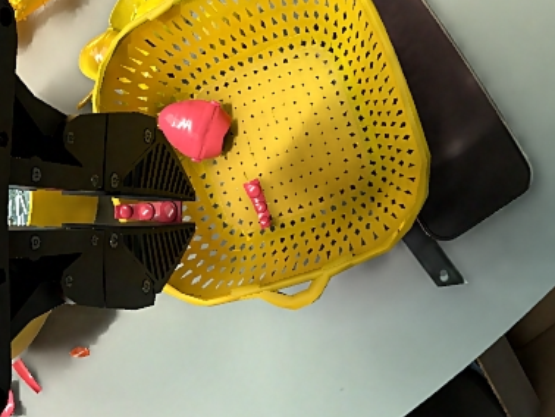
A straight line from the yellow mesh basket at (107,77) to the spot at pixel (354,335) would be 22 centimetres long.
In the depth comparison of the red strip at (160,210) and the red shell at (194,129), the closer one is the red strip.
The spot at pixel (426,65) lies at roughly 28 centimetres from the camera.
